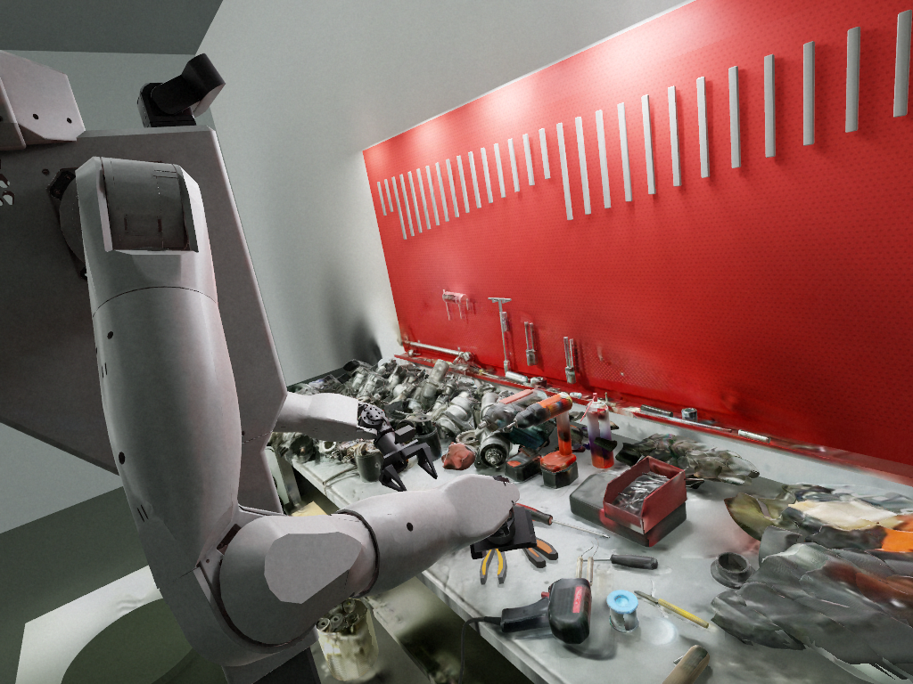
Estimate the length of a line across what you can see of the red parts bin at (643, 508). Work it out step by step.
Real size ≈ 17.8 cm
Edges: (611, 520), (677, 467)
Size in pixels = √((677 − 611)² + (520 − 467)²) = 85 px
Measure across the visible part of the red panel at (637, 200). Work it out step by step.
Real size ≈ 89.6 cm
Edges: (637, 26), (637, 403)
Size in pixels = 403 − 26 = 377 px
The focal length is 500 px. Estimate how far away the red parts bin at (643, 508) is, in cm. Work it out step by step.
Distance from the camera = focal length × real size / size in pixels = 500 × 17.8 / 85 = 104.7 cm
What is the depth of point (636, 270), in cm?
124.8
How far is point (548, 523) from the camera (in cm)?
111.0
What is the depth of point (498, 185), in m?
1.543
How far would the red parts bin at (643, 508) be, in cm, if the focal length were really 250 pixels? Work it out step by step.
Distance from the camera = focal length × real size / size in pixels = 250 × 17.8 / 85 = 52.4 cm
